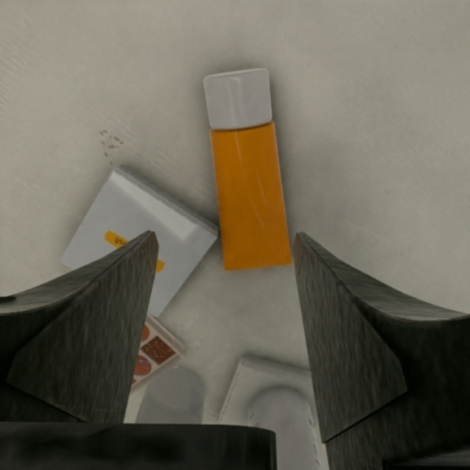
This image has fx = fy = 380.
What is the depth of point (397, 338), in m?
0.062
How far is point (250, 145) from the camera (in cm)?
19.8
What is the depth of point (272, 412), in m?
0.252
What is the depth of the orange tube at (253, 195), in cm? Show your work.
True size ≈ 3.8 cm
Edges: (217, 200), (282, 192)
Apparent size = √((282 − 217)² + (200 − 192)²) = 65 px
Depth = focal length × true size / apparent size = 380 × 3.8 / 65 = 22.2 cm
